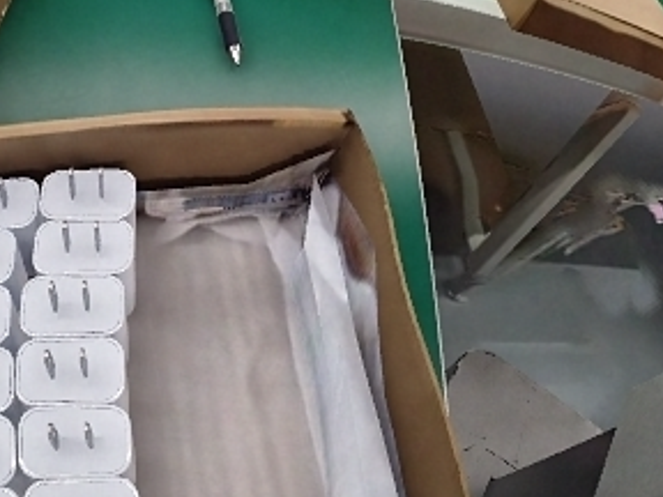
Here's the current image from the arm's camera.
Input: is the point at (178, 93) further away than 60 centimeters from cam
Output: no
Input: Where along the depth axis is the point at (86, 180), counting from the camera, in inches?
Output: Maybe 9.9 inches.
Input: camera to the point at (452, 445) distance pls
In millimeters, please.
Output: 215 millimeters.
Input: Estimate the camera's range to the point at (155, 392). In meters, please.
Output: The depth is 0.253 meters.
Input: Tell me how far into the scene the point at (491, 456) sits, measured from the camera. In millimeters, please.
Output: Depth: 840 millimeters.
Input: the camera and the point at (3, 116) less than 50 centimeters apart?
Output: yes
